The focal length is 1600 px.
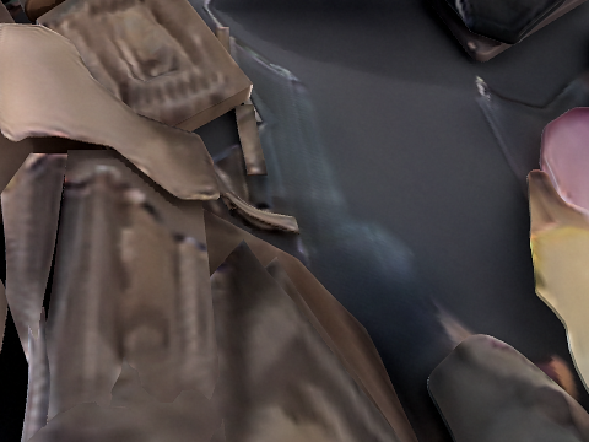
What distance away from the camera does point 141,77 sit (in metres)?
0.787

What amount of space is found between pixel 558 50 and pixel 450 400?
0.846ft

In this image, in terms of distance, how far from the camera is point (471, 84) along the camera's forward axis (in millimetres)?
835

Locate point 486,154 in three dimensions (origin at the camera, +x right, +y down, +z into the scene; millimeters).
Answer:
(96, -34, 801)

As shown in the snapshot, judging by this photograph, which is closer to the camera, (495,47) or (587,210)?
(587,210)

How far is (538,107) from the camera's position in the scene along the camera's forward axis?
0.830m

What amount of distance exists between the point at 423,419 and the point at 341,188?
13.6cm

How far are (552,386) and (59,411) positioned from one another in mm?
217

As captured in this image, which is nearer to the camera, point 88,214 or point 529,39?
point 88,214

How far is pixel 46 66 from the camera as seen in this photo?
0.745 meters

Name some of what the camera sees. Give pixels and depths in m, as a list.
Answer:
- brown ridged scrap (129, 247): 0.682 m

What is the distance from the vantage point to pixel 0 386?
0.667 m

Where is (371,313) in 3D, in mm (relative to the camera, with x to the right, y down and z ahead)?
(35, 42, 721)

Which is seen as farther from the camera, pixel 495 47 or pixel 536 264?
pixel 495 47

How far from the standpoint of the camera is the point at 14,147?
0.727 meters

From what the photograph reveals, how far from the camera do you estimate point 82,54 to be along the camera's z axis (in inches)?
30.80

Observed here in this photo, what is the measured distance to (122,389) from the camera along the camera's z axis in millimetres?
626

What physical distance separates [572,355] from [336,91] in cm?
20.3
